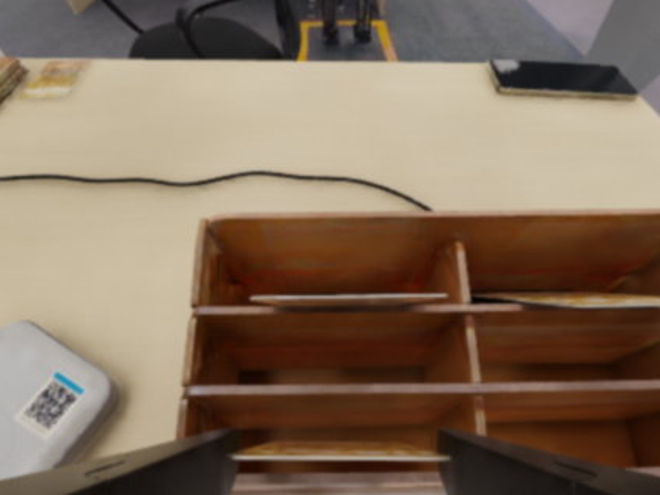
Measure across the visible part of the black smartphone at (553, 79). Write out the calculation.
Actual size ≈ 16.6 cm
Opposite edges: (488, 76), (631, 83)
Size in pixels = sqrt((631 - 488)^2 + (83 - 76)^2) = 143 px
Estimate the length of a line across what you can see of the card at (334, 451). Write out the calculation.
Actual size ≈ 5.4 cm
Opposite edges: (242, 451), (429, 451)
Size in pixels = 429 - 242 = 187 px
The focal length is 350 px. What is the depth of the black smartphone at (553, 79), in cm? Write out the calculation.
Distance = focal length * actual size / size in pixels = 350 * 16.6 / 143 = 40.6 cm
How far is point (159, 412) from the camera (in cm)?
20.4
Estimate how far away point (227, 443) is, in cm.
8.3
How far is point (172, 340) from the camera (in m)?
0.231
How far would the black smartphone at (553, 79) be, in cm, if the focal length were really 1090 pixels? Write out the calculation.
Distance = focal length * actual size / size in pixels = 1090 * 16.6 / 143 = 126.5 cm
